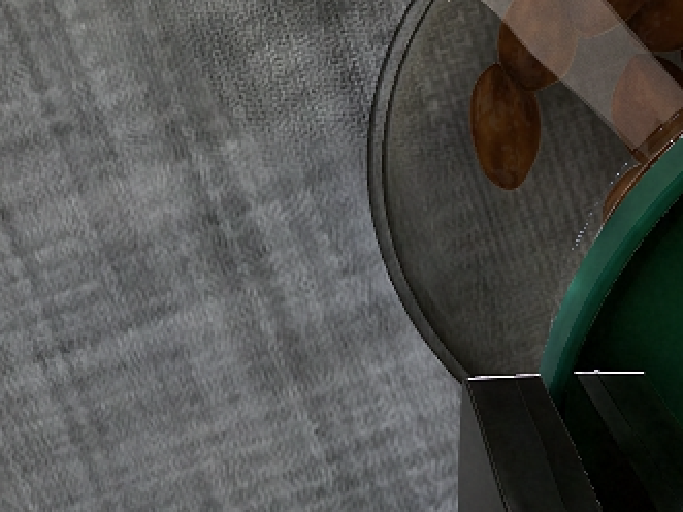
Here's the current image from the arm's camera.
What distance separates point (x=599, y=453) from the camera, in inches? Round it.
6 inches.
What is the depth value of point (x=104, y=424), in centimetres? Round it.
32 centimetres.
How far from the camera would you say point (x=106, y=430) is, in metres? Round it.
0.32 metres.
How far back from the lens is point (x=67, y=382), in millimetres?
315 millimetres.
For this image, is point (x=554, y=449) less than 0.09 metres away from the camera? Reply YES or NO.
NO.
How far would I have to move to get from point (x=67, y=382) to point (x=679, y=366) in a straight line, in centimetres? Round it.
16 centimetres.
